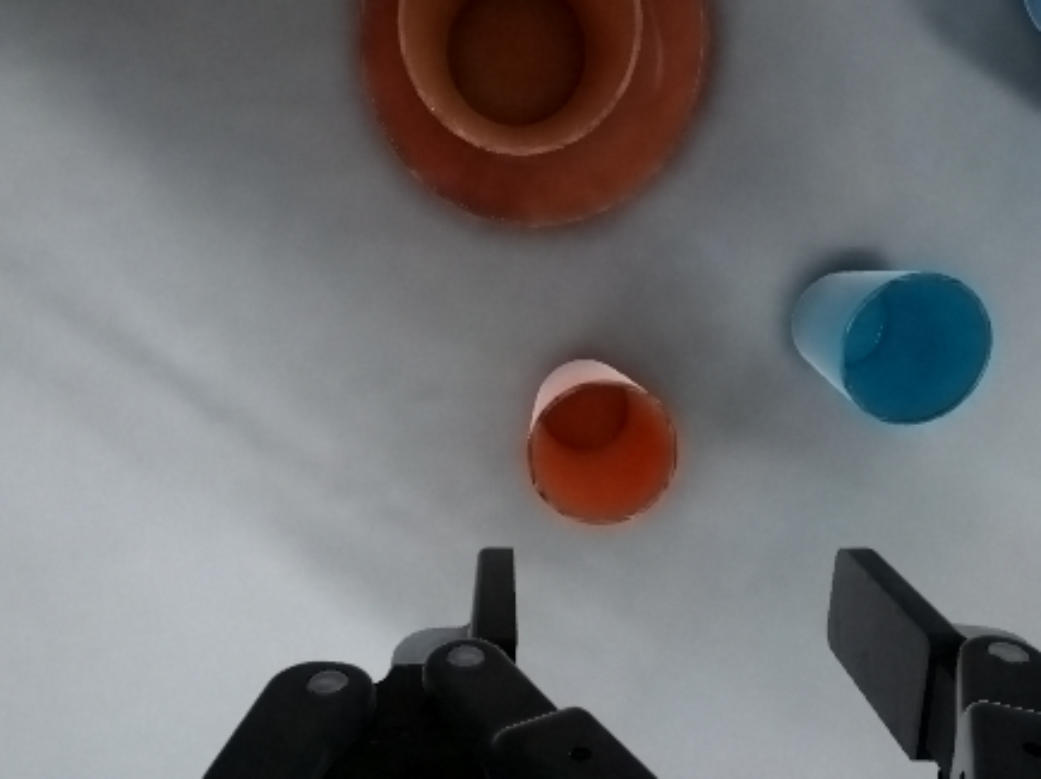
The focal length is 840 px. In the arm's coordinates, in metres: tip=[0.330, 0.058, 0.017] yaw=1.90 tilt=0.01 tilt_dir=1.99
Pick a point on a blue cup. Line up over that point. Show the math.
Blue cup: pixel (895, 370)
Going straight down, the gripper lands at: (601, 429)
Error right in the image ~ 0.087 m
Error up in the image ~ 0.024 m
Image right, in the arm's axes = (cos(yaw), sin(yaw)) = (cos(1.90), sin(1.90)) = (-0.323, 0.946)
Image up, in the arm's axes = (-sin(yaw), cos(yaw)) = (-0.946, -0.323)
Move = error right * image right + error up * image up = 0.087 * (-0.323, 0.946) + 0.024 * (-0.946, -0.323) = (-0.051, 0.075) m
Goal = tip + move = (0.330, 0.058) + (-0.051, 0.075) = (0.279, 0.133) m
Length of the move = sqrt((-0.051)**2 + 0.075**2) = 0.091 m
Lined up before the move (within 0.02 m)? 0.091 >= 0.02, so no
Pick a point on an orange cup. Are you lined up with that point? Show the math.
Orange cup: pixel (514, 46)
Going straight down, the gripper lands at: (601, 429)
Error right in the image ~ -0.030 m
Error up in the image ~ 0.115 m
Image right, in the arm's axes = (cos(yaw), sin(yaw)) = (cos(1.90), sin(1.90)) = (-0.323, 0.946)
Image up, in the arm's axes = (-sin(yaw), cos(yaw)) = (-0.946, -0.323)
Move = error right * image right + error up * image up = -0.030 * (-0.323, 0.946) + 0.115 * (-0.946, -0.323) = (-0.099, -0.066) m
Goal = tip + move = (0.330, 0.058) + (-0.099, -0.066) = (0.231, -0.008) m
Length of the move = sqrt((-0.099)**2 + (-0.066)**2) = 0.119 m
Lined up (within 0.02 m)? 0.119 >= 0.02, so no
